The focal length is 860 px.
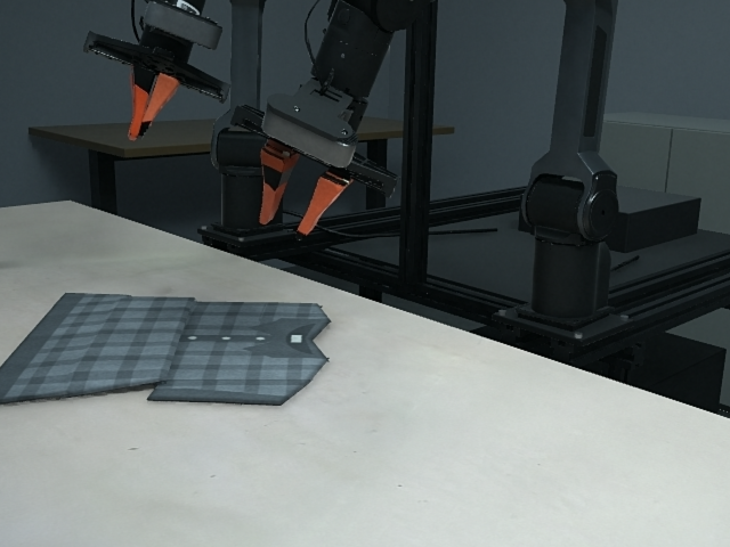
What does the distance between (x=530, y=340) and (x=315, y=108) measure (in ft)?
1.38

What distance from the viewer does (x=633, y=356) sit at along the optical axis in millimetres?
1018

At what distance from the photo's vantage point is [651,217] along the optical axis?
147.9 centimetres

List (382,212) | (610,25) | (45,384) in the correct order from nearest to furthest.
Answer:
(45,384)
(610,25)
(382,212)

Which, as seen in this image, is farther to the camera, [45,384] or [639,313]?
[639,313]

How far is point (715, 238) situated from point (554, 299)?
0.77m

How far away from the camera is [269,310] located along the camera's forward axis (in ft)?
3.37

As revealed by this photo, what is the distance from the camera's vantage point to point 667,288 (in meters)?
1.22

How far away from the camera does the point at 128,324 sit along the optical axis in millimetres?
957

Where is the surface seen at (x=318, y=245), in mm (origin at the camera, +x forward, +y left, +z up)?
(1444, 77, 47)

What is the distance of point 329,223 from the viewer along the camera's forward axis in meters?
1.55

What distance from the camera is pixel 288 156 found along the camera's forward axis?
798 millimetres

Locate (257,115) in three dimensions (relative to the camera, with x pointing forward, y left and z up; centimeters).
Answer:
(79.4, 9.9, 14.5)

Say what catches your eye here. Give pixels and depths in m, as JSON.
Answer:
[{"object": "plaid shirt", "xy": [146, 353], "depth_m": 0.869}]

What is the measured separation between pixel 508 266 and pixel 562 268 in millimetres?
406

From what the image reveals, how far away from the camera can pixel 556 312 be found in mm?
955

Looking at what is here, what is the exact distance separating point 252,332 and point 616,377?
530 millimetres

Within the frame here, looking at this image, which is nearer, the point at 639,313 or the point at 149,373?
the point at 149,373
